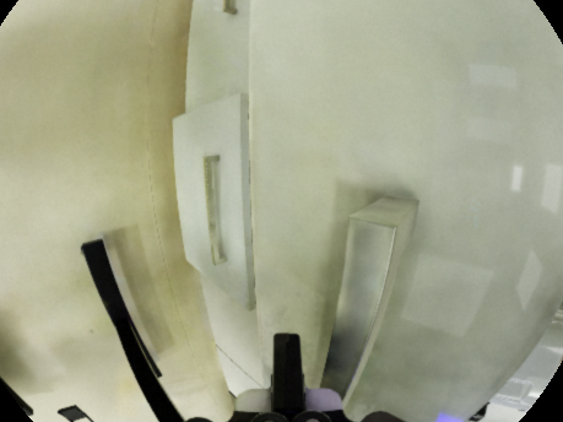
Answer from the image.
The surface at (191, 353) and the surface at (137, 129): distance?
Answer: Approx. 98.3 centimeters.
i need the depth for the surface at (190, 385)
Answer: Approx. 88.4 centimeters.
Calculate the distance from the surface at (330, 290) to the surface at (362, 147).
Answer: Approx. 6.5 centimeters.
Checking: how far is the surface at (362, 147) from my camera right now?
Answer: Approx. 7.6 centimeters.
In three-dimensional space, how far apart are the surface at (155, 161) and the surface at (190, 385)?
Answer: Approx. 112.7 centimeters.
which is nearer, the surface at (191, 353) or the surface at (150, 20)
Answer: The surface at (150, 20).
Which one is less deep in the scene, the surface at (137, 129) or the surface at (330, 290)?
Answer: The surface at (330, 290).
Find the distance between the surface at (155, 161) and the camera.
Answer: Approx. 63.3 centimeters.
